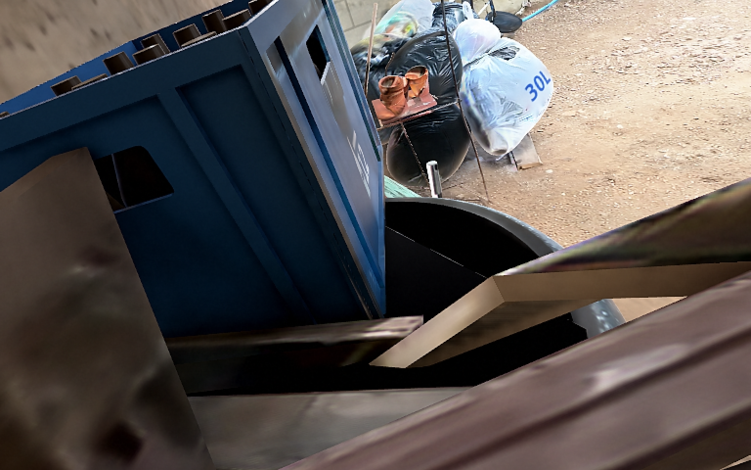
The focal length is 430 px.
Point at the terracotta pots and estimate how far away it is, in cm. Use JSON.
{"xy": [394, 82], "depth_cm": 165.2}
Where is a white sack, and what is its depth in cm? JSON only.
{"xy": [513, 102], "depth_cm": 204.1}
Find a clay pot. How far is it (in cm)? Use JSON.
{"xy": [415, 76], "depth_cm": 177.5}
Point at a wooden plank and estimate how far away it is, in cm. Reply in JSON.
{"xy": [704, 252], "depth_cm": 22.7}
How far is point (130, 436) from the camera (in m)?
0.172
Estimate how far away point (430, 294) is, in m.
0.379
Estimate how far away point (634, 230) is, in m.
0.245
